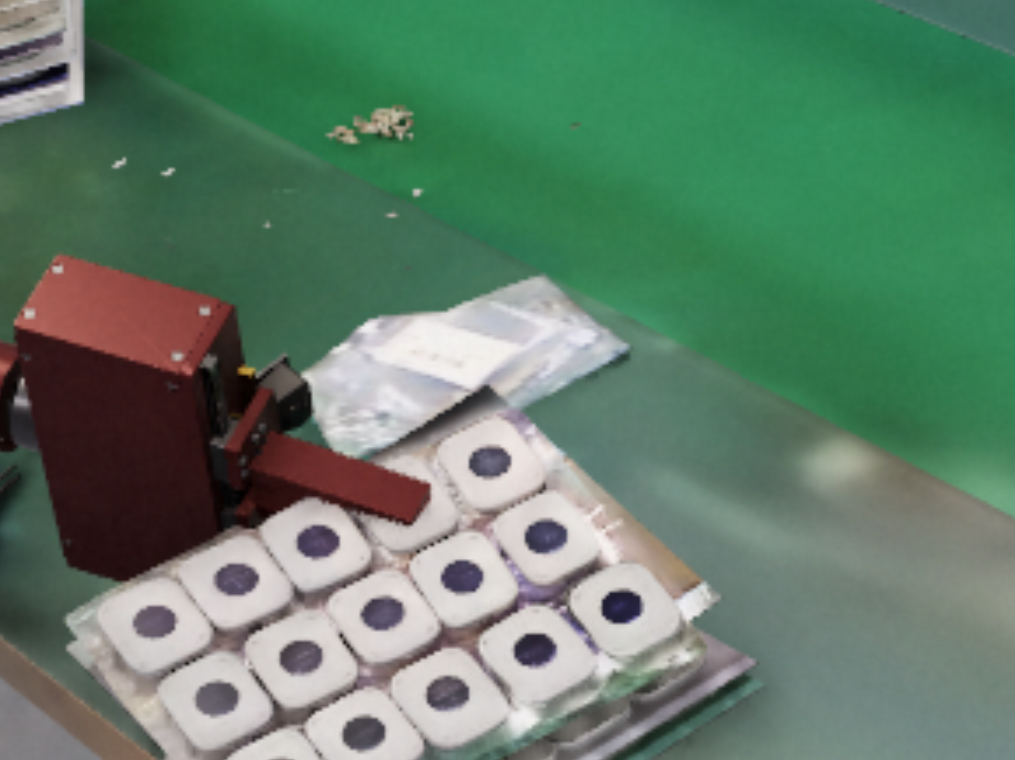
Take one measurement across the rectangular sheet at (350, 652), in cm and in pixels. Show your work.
True size: about 22.3 cm
Endpoints: (168, 753), (620, 504)
Size in pixels = sqrt((620 - 168)^2 + (753 - 504)^2) = 516 px
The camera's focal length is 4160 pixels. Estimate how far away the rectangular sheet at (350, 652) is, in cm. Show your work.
Depth = focal length * true size / size in pixels = 4160 * 22.3 / 516 = 179.8 cm
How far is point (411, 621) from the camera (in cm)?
173.1
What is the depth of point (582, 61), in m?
2.320
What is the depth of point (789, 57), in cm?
226.6
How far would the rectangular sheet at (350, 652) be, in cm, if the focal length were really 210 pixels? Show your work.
Depth = focal length * true size / size in pixels = 210 * 22.3 / 516 = 9.1 cm
